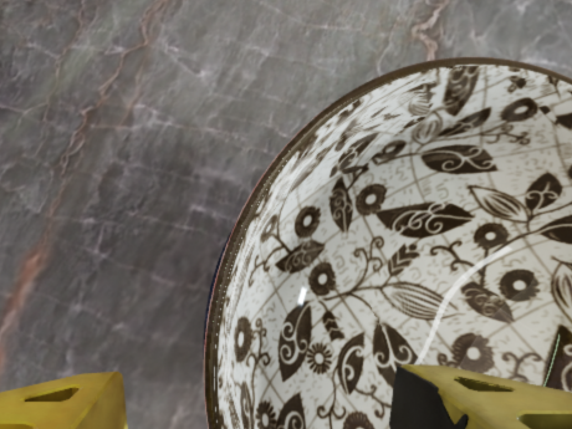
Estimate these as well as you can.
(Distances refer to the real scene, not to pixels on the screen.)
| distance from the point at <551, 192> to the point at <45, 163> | 15.1 centimetres |
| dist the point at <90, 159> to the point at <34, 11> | 5.9 centimetres |
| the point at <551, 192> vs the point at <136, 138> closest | the point at <551, 192> |
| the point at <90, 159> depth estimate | 17.1 centimetres |
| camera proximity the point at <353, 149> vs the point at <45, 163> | the point at <353, 149> |
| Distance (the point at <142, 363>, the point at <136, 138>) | 7.5 centimetres |
